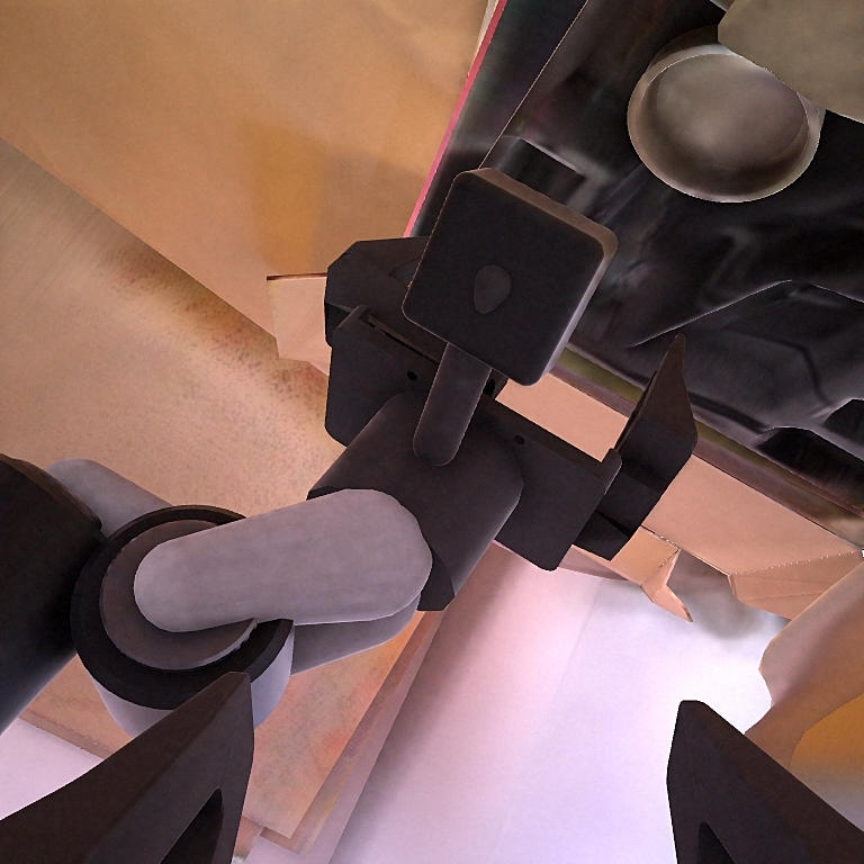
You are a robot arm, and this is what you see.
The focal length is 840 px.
From the hand camera, give the surface at column 861, row 242's vertical offset from the gripper centerline. Report lengths in centimeters.
=> up 0.4cm
From the hand camera, give the surface at column 520, row 216's vertical offset from the gripper centerline. Report lengths in centimeters.
=> up 4.8cm
Relative to my fingertips, how far to the side is the surface at column 861, row 242? Report lengths in centimeters.
=> right 18.3cm
Should the hand be moved left or right to match up with the surface at column 180, row 604?
=> left
Along the approach direction, how far is the surface at column 180, row 604 past the fingertips? Report lengths in centimeters.
=> 7.9cm
